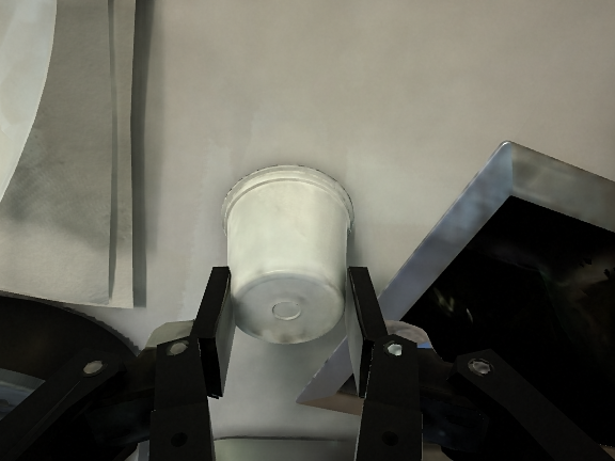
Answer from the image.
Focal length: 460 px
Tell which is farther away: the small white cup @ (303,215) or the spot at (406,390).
the small white cup @ (303,215)
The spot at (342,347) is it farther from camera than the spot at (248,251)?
yes
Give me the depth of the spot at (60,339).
196 millimetres
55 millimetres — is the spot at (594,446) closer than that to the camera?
no
